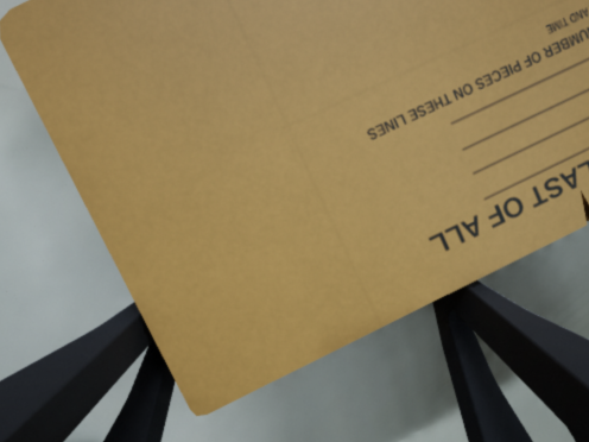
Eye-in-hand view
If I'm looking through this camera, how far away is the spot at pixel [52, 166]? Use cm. 23.7
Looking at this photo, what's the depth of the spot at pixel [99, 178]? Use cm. 8.6
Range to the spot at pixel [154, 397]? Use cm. 9.8
